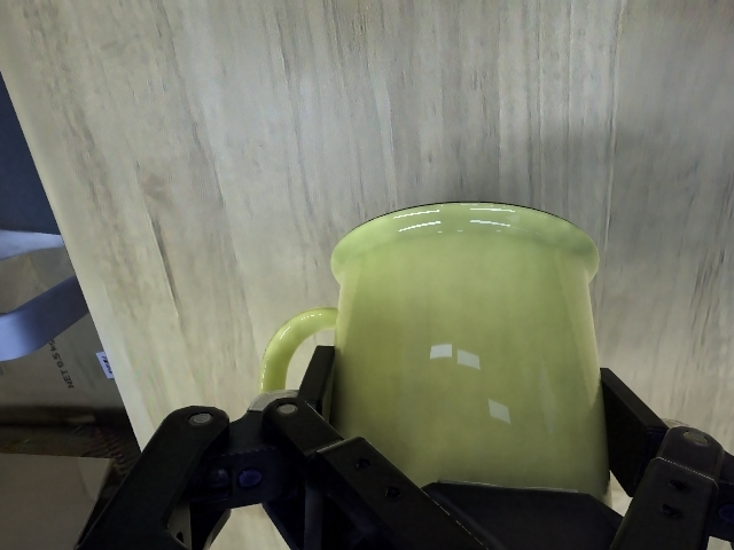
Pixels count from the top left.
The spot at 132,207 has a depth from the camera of 28 cm.
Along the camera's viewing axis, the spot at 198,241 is 28 cm out.
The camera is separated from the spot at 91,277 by 31 cm.
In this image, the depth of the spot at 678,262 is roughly 21 cm.
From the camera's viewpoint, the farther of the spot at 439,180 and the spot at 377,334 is the spot at 439,180.
